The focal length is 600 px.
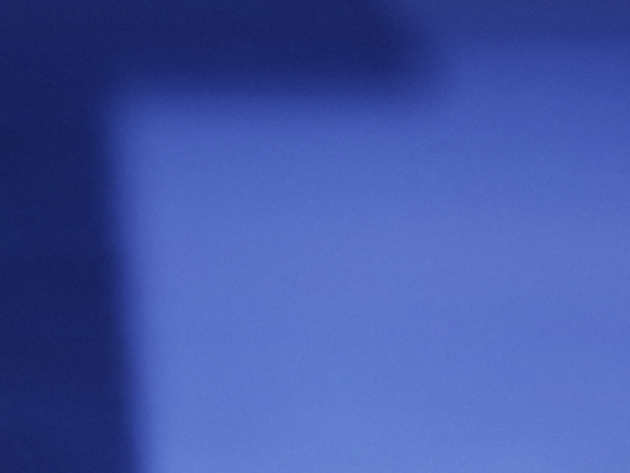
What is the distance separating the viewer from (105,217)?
0.031 meters

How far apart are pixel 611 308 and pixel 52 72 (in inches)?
1.25

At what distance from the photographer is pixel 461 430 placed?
0.125 feet

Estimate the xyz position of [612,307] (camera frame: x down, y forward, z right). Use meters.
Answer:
(0.004, 0.030, 0.015)

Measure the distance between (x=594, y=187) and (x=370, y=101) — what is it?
12mm

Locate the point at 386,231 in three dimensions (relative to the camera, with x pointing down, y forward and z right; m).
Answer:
(0.000, 0.030, 0.004)

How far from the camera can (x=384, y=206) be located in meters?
0.029

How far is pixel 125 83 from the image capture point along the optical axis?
3.2 cm

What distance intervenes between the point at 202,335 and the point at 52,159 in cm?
1.2

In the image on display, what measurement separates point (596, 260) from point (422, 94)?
12mm

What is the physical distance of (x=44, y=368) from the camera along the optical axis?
3.5 cm

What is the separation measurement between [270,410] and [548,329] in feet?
0.057

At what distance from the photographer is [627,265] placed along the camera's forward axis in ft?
0.096

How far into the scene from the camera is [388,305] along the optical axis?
3.1 centimetres

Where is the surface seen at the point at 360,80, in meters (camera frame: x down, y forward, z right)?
(-0.008, 0.031, 0.002)

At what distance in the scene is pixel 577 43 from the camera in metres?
0.032

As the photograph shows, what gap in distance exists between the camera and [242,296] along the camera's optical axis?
31 mm
